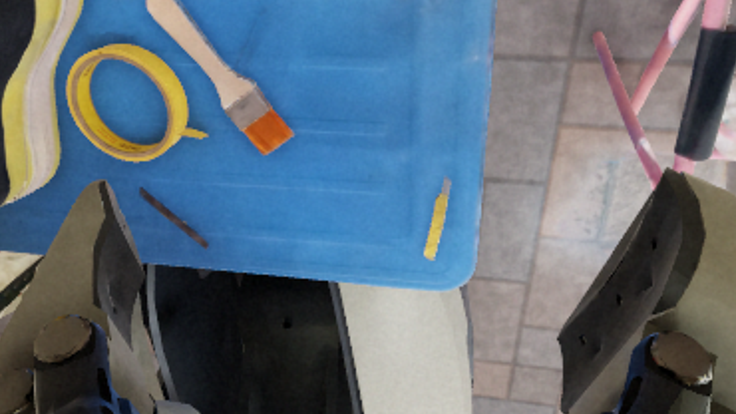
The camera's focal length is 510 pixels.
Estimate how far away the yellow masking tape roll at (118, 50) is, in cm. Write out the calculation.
Real size ≈ 8.7 cm
Opposite edges: (101, 48), (155, 157)
Size in the image = √((155 - 101)² + (157 - 48)²) = 122 px
Distance = focal length · real size / size in the image = 510 · 8.7 / 122 = 36.4 cm
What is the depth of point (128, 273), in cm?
11.1
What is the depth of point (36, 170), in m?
0.411
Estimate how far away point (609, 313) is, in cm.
10.6
